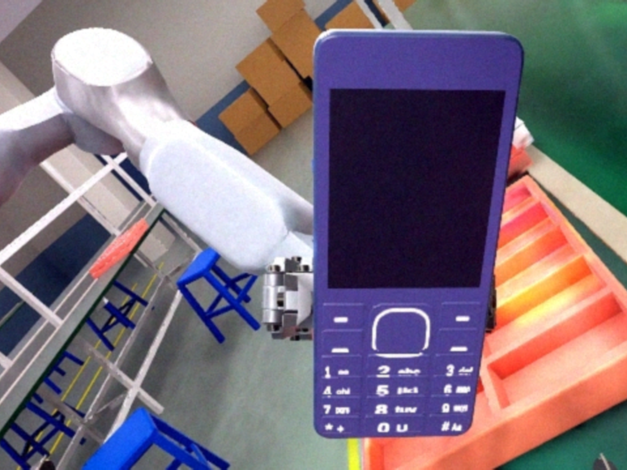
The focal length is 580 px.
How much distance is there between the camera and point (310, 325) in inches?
8.13

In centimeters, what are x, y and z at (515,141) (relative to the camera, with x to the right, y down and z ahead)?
(33.8, -15.6, 95.1)

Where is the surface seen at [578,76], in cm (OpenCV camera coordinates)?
(50.6, -30.4, 108.2)

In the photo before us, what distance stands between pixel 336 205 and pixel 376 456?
50.2cm

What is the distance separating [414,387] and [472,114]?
9.0 centimetres

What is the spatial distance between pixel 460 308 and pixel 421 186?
4.3 cm

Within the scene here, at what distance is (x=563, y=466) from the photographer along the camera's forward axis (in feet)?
1.577

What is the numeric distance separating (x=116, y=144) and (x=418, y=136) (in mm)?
530

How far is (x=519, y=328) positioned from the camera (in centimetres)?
61.8

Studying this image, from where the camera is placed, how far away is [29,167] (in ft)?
1.916

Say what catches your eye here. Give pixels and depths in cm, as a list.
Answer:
- phone (412, 119): 15.3 cm

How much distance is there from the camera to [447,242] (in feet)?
0.550

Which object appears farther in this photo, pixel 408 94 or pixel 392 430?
pixel 392 430

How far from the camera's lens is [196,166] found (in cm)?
50.5

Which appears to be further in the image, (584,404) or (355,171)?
(584,404)

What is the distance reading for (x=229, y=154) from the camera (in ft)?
1.699

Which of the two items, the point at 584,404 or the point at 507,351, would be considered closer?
the point at 584,404

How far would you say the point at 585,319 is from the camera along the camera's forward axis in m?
0.542
